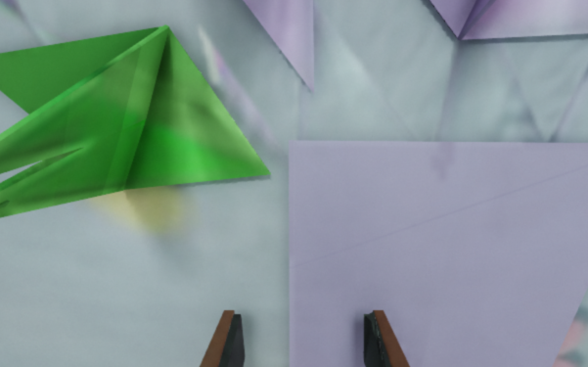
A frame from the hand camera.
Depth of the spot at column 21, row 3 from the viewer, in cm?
9 cm from the camera.
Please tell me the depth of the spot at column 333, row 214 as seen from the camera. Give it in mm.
118 mm from the camera.
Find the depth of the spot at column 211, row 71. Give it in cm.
10 cm, roughly.
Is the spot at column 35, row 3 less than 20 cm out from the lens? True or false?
True
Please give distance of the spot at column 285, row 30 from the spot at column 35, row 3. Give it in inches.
About 3 in apart.
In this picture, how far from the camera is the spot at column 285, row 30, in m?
The camera is 0.09 m from the spot at column 285, row 30.
